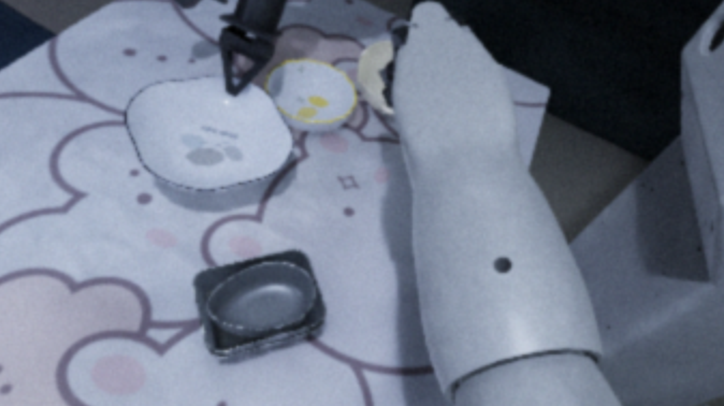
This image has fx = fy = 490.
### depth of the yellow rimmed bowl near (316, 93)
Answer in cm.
87.0cm.

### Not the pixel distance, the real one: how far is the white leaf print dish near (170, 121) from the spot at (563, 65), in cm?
168.1cm.

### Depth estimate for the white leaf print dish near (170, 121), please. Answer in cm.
70.2cm.

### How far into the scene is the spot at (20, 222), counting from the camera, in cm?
65.5cm.

